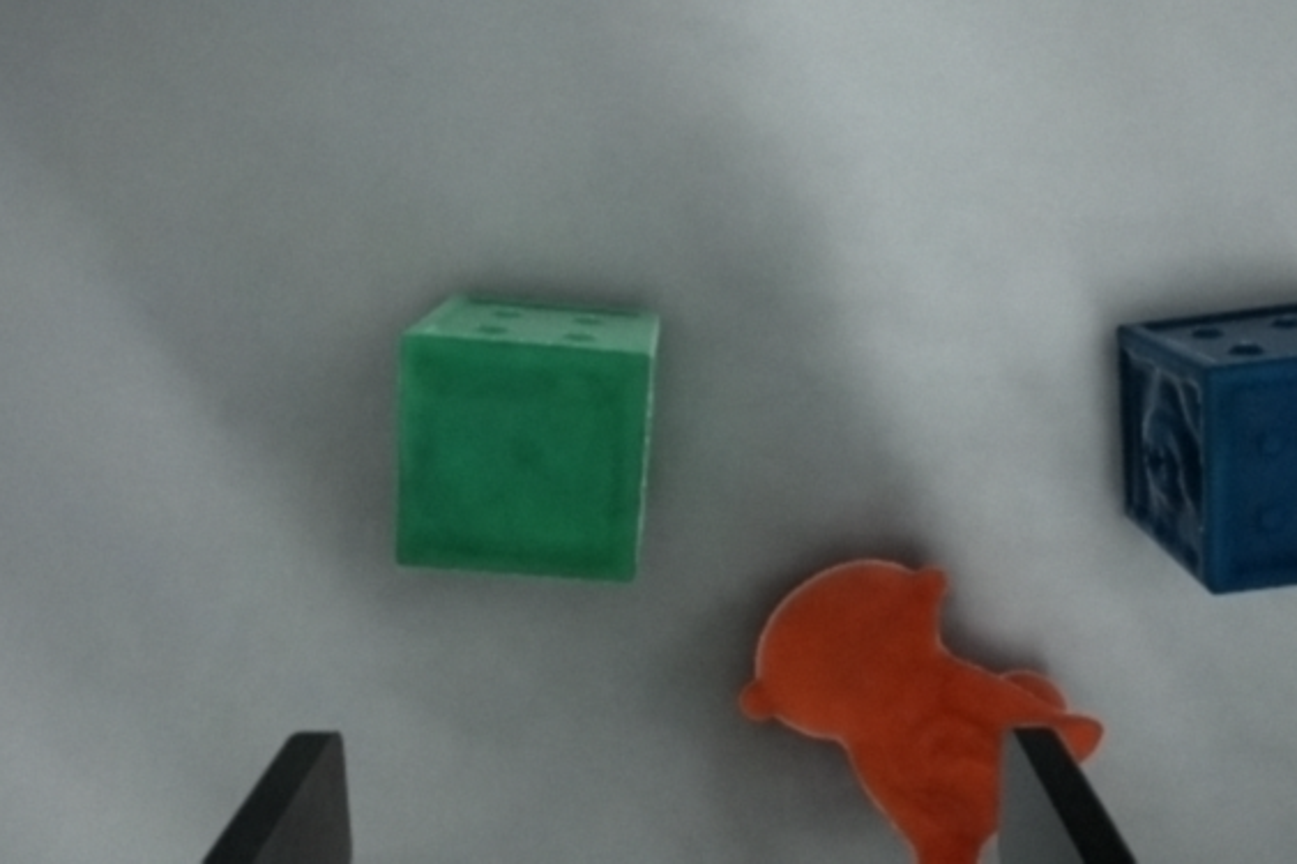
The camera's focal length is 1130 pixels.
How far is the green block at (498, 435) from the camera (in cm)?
24.7
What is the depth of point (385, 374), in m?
0.298
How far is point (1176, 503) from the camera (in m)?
0.276
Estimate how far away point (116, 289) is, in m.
0.292
